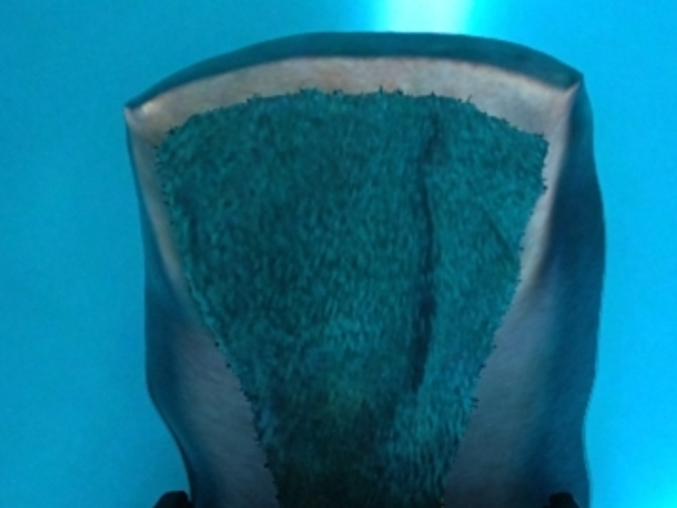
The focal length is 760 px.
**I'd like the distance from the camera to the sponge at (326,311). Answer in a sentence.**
From the viewpoint of this photo, the sponge at (326,311) is 9 cm away.

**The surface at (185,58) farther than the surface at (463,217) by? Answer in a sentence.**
From the camera, the surface at (185,58) is more distant than the surface at (463,217) by 7 cm.

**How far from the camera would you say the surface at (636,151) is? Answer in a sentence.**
The surface at (636,151) lies at roughly 16 cm from the camera.

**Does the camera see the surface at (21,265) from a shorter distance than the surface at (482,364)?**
No.

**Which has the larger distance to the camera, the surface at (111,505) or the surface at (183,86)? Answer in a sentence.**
Out of the surface at (111,505) and the surface at (183,86), the one further from the camera is the surface at (111,505).

